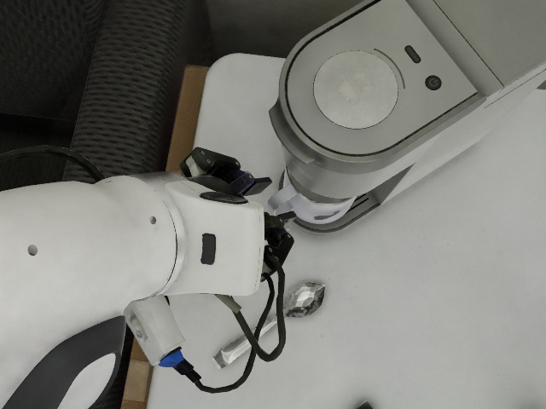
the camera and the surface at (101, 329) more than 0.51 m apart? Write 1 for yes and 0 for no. 0
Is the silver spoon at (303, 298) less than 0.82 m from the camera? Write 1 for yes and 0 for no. 1
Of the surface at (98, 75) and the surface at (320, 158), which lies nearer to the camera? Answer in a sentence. Weighing the surface at (98, 75) against the surface at (320, 158) for camera distance, the nearer is the surface at (320, 158).
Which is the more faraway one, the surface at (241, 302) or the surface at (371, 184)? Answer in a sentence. Of the surface at (241, 302) and the surface at (371, 184), the one farther from the camera is the surface at (241, 302).
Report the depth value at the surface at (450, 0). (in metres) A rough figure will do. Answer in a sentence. The surface at (450, 0) is at a depth of 0.41 m.
